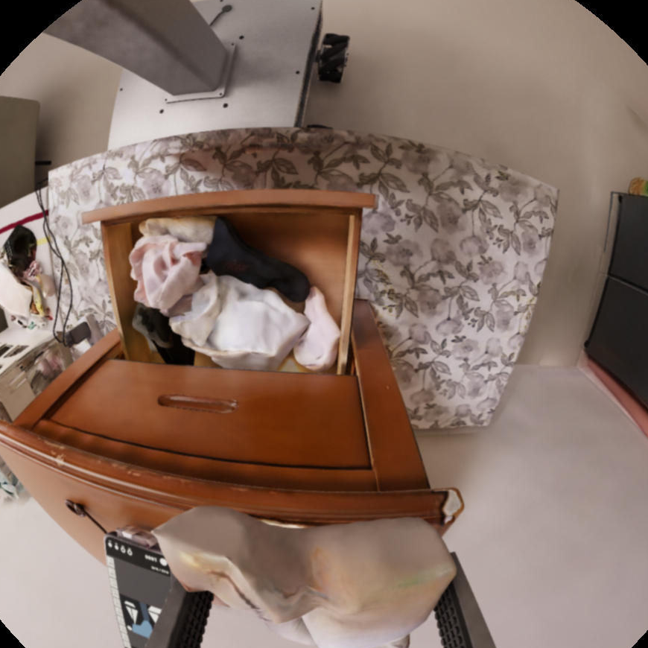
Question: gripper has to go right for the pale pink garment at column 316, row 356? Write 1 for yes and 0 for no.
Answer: 0

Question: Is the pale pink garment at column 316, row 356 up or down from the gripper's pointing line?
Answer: down

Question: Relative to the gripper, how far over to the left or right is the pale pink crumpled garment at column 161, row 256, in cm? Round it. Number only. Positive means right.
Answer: -22

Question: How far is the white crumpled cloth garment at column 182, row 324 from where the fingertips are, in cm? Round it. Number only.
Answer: 35

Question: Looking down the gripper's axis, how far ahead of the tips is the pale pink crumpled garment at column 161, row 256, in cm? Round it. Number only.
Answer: 28

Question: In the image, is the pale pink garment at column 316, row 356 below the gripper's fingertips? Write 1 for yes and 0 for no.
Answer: 0

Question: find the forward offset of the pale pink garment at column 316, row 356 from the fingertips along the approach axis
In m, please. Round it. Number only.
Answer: 0.33

